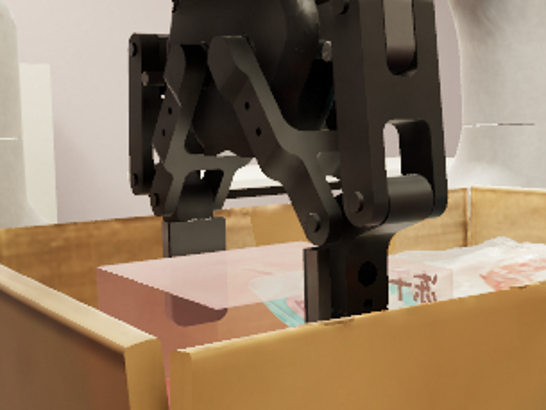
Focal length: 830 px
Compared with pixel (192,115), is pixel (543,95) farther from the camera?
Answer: Yes.
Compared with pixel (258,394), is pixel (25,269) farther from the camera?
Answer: Yes.
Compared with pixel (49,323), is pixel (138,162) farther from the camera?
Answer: Yes.
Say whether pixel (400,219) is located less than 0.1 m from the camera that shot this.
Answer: No.
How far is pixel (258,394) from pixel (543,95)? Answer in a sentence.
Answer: Between pixel (258,394) and pixel (543,95), the distance is 0.567 m.
